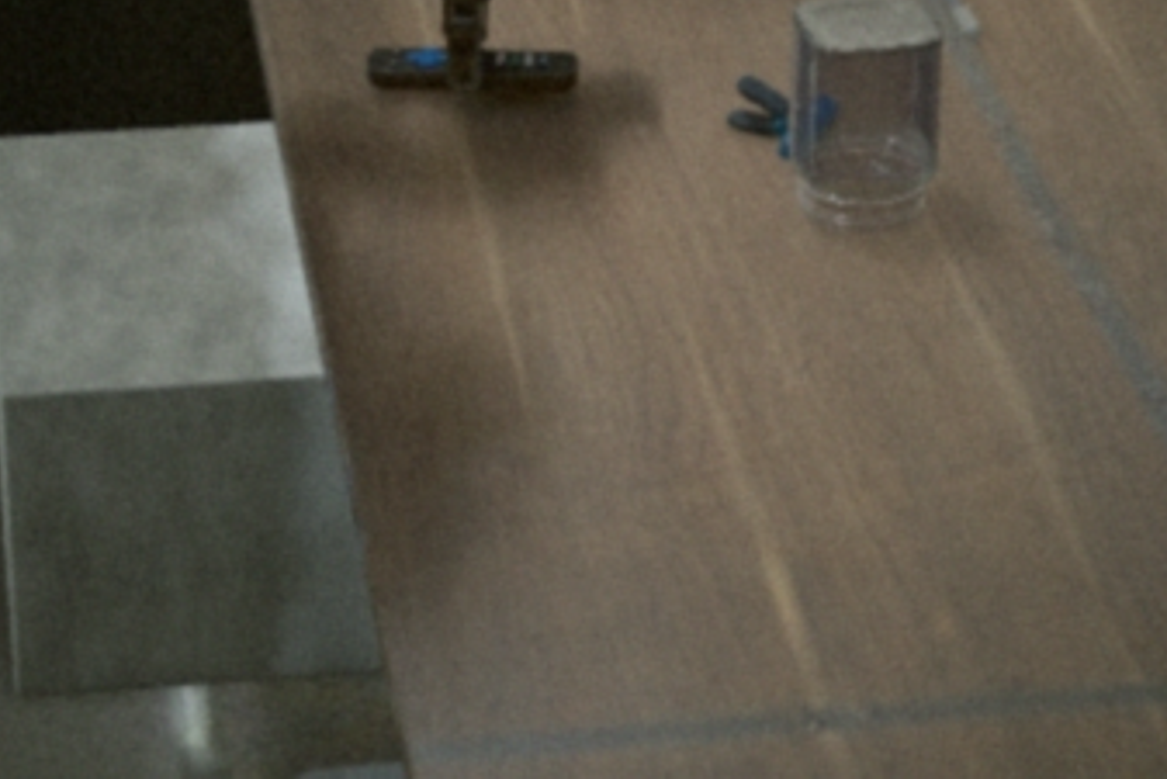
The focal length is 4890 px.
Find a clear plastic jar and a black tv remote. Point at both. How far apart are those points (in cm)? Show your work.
Clear plastic jar: pixel (891, 122), depth ≈ 302.3 cm
Black tv remote: pixel (524, 77), depth ≈ 322.3 cm
Offset across the image ≈ 23.2 cm
Depth offset = 322.3 - 302.3 = 20.0 cm
Total distance = √(offset across the image² + depth offset²) = √(23.2² + 20.0²) = 30.6 cm
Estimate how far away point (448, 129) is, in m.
3.192
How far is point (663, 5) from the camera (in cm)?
337.0
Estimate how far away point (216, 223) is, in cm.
432.8
